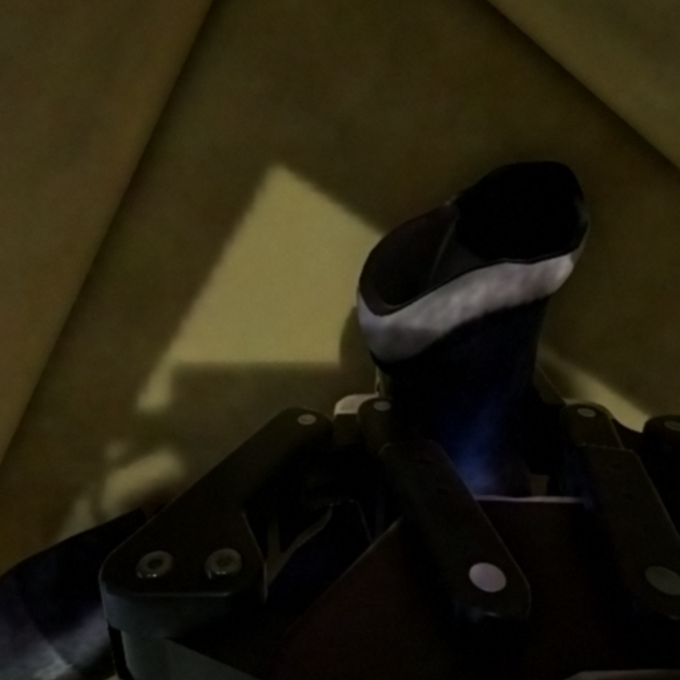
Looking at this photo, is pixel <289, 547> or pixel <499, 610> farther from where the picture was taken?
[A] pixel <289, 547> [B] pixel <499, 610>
A
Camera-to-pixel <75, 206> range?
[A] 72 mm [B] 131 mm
B
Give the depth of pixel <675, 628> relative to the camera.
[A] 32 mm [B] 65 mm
B
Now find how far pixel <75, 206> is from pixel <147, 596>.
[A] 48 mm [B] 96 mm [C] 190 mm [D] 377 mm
B
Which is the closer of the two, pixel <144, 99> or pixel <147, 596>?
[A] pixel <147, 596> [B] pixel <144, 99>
A
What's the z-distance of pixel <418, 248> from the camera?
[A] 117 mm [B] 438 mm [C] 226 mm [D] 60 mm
A
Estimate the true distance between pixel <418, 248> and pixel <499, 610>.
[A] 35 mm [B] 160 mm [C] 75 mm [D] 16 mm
C
